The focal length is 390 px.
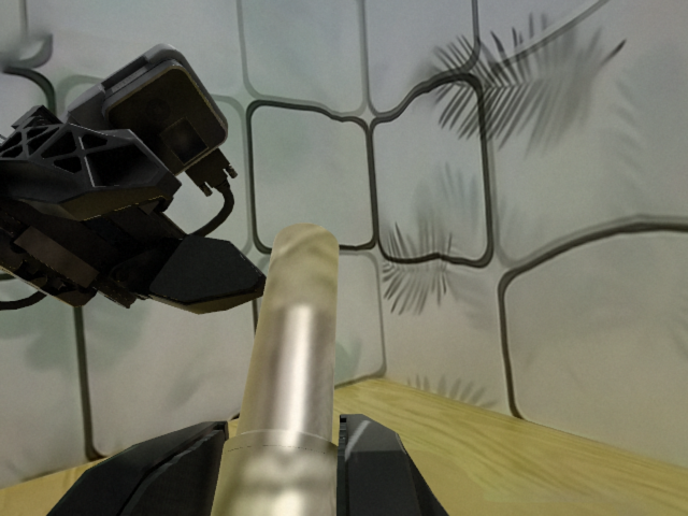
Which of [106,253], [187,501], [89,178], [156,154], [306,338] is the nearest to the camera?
[187,501]

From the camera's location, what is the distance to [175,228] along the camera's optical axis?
0.612 feet

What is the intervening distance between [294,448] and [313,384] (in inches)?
0.48

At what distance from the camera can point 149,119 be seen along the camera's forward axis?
0.177m

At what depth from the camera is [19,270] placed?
0.454 ft

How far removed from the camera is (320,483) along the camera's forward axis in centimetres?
6.1

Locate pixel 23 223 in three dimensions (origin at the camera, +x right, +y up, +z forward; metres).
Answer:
(-0.111, 0.012, 0.136)

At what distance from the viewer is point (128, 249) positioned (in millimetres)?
174

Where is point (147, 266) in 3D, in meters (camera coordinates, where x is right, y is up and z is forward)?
(-0.084, -0.003, 0.169)

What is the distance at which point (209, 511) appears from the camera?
65 mm

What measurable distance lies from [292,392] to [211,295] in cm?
7.4

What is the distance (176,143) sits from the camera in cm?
19.9

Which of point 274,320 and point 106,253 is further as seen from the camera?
point 106,253

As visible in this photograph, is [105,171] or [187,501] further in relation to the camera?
[105,171]

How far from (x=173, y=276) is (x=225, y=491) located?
0.103 metres

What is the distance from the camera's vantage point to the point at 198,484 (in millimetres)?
61
